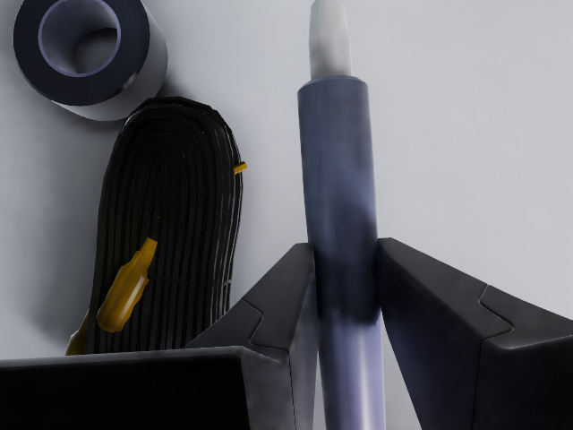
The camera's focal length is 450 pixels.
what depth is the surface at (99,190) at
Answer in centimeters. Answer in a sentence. I'd estimate 17.8 centimeters.
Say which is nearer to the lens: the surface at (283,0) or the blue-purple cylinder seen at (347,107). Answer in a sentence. The blue-purple cylinder seen at (347,107) sits closer.
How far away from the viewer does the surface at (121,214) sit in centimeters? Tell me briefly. Approximately 14.5 centimeters.
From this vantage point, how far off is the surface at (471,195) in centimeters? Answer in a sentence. That's 17.3 centimeters.
